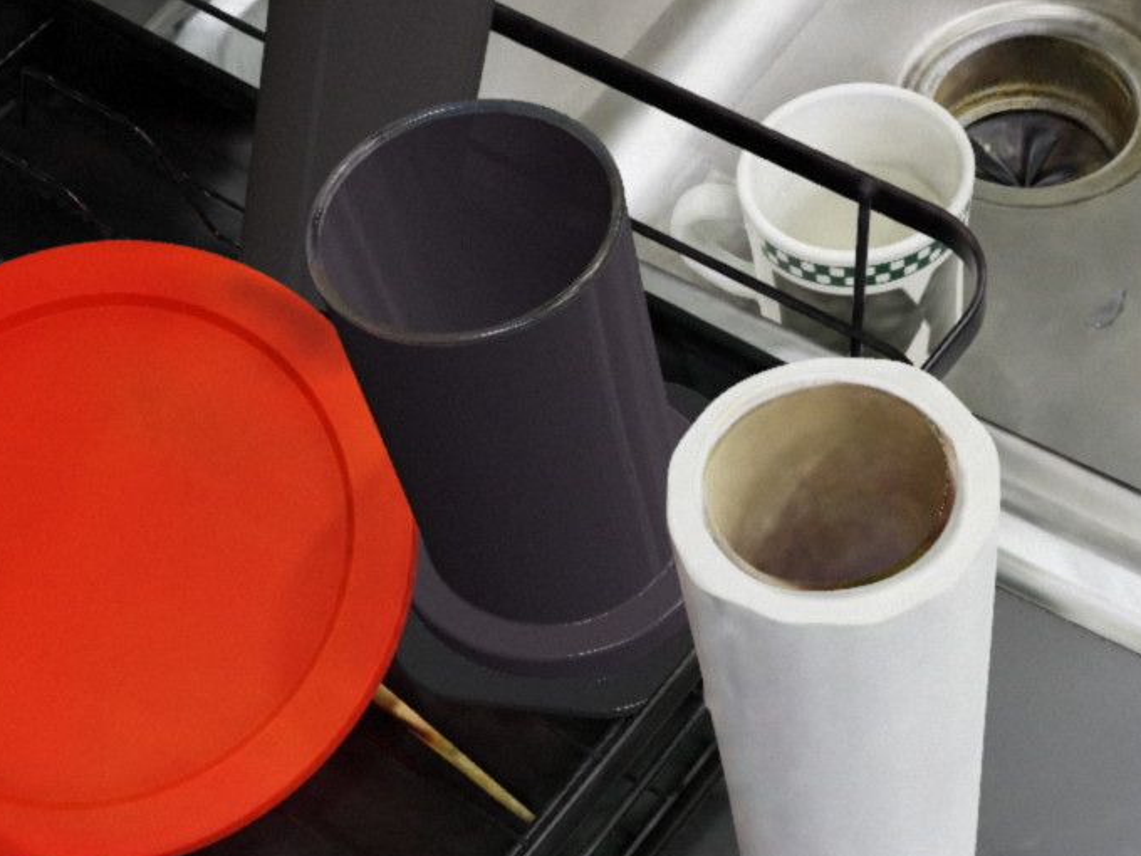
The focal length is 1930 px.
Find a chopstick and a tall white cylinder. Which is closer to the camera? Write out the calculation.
Chopstick: at (396, 704), depth ~ 48.1 cm
Tall white cylinder: at (866, 761), depth ~ 32.8 cm
Comparison: 32.8 < 48.1
Closer to the camera: tall white cylinder
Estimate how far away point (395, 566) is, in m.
0.458
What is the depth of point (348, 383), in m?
0.470
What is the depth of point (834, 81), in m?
0.804
